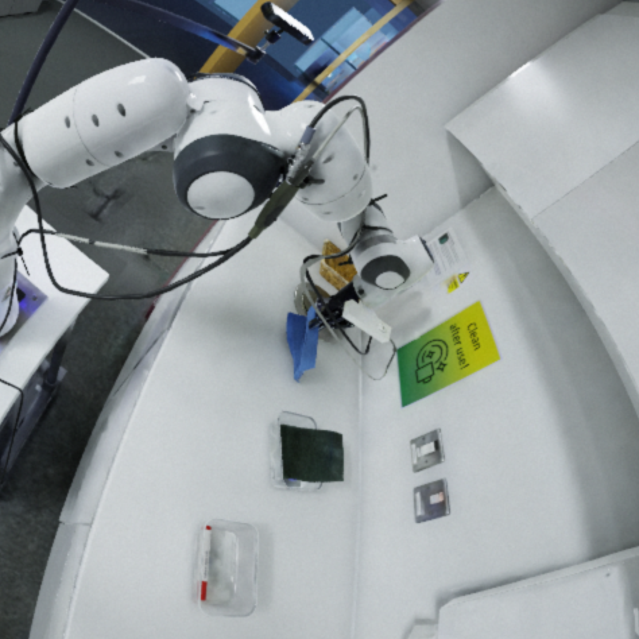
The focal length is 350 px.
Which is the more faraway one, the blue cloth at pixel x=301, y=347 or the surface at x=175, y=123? the blue cloth at pixel x=301, y=347
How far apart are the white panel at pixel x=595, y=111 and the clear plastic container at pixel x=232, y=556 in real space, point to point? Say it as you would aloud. one thousand eighty-one millimetres
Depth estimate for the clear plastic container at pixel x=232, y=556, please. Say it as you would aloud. five hundred nine millimetres
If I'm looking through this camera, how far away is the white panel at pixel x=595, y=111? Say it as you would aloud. four hundred fifty-two millimetres
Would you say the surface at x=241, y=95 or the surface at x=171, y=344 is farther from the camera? the surface at x=171, y=344
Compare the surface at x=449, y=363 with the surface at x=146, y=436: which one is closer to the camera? the surface at x=146, y=436
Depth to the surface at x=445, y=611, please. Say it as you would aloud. three hundred eighty-five millimetres
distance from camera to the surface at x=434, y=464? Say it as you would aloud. seven hundred one millimetres
